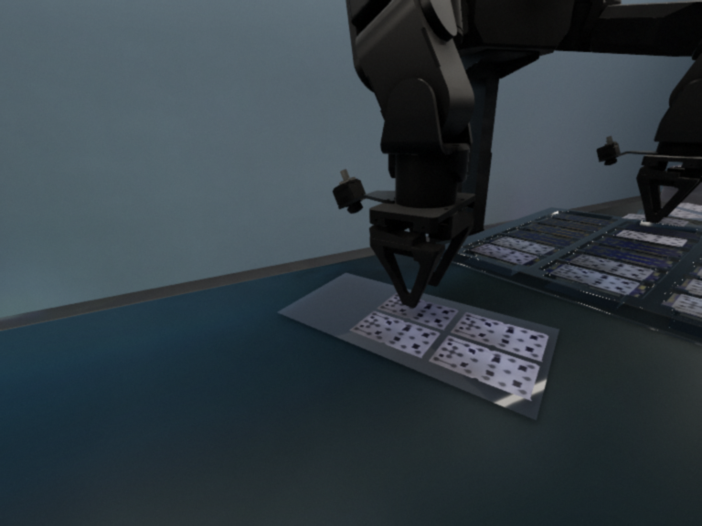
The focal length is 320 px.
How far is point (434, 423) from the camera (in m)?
0.219
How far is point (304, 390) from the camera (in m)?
0.253
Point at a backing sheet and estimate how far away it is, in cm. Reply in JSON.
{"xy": [356, 292], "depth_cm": 39.3}
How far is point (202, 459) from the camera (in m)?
0.202
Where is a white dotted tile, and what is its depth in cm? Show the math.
Pixel: (489, 250)
Opposite edges: (478, 247), (529, 260)
Apparent size = √((529 − 478)² + (260 − 247)²) = 53 px
Physical size ≈ 7.4 cm
Depth = focal length × physical size / apparent size = 320 × 7.4 / 53 = 44.7 cm
